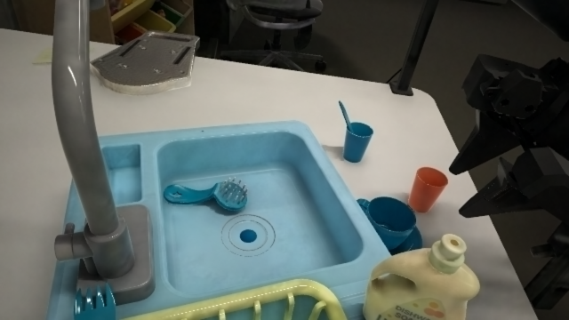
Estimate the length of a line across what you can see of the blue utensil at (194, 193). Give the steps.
Physical size ≈ 9.4 cm
Endpoints: (163, 193), (246, 193)
Size in pixels = 246 − 163 = 83 px
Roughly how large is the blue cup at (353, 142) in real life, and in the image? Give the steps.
Physical size ≈ 6.3 cm
Endpoints: (347, 160), (362, 123)
Size in pixels = √((362 − 347)² + (160 − 123)²) = 40 px
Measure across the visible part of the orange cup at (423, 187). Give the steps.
Physical size ≈ 3.7 cm
Endpoints: (413, 181), (438, 197)
Size in pixels = √((438 − 413)² + (197 − 181)²) = 30 px
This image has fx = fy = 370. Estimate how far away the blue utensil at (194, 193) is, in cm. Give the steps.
Depth = focal length × physical size ÷ size in pixels = 370 × 9.4 ÷ 83 = 41.9 cm
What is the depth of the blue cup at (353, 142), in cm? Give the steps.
Depth = focal length × physical size ÷ size in pixels = 370 × 6.3 ÷ 40 = 58.3 cm
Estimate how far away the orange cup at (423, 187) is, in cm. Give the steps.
Depth = focal length × physical size ÷ size in pixels = 370 × 3.7 ÷ 30 = 45.6 cm
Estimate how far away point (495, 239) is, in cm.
48.9
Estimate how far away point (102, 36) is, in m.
1.18
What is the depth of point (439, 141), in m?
0.67
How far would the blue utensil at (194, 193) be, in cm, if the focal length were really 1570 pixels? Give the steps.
Depth = focal length × physical size ÷ size in pixels = 1570 × 9.4 ÷ 83 = 177.8 cm
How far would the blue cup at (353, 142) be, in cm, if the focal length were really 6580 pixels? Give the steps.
Depth = focal length × physical size ÷ size in pixels = 6580 × 6.3 ÷ 40 = 1036.3 cm
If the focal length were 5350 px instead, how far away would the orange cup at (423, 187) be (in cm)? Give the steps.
Depth = focal length × physical size ÷ size in pixels = 5350 × 3.7 ÷ 30 = 659.8 cm
